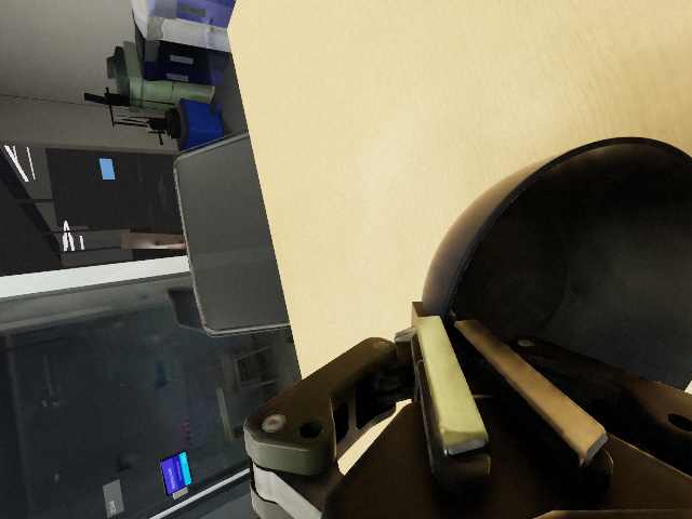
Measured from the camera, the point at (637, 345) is twenty centimetres away.
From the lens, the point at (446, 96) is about thirty-four centimetres away.
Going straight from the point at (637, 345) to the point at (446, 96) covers twenty-seven centimetres.
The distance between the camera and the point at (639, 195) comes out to seventeen centimetres.
